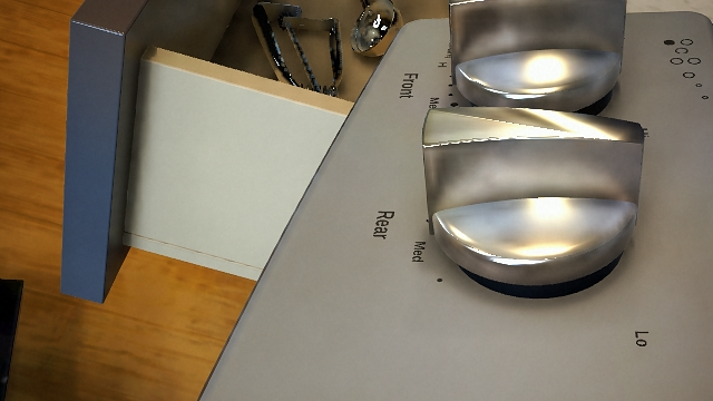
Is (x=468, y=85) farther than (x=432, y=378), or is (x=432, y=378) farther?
(x=468, y=85)

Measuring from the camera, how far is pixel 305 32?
658 mm

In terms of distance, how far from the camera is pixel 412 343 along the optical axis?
222 millimetres

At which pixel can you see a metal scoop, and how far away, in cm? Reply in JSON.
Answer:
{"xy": [263, 16], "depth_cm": 62.4}

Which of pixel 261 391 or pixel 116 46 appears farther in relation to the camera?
pixel 116 46

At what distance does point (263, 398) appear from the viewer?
214 mm

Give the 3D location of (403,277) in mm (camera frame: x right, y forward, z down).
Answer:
(12, 239, 20)

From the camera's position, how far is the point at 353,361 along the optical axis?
8.65 inches

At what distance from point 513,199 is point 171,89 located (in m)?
0.228

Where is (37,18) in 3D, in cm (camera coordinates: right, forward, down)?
(-62.3, 181.4, -35.6)

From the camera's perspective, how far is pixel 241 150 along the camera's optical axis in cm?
43.5

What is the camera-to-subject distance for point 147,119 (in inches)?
16.97

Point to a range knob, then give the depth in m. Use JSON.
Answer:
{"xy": [560, 214], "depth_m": 0.226}

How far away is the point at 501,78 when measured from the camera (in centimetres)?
27.7

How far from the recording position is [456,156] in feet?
0.736

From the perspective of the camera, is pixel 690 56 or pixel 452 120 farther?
pixel 690 56

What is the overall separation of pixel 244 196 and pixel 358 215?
201mm

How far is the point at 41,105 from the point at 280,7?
1106mm

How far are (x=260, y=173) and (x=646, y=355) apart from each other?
261 mm
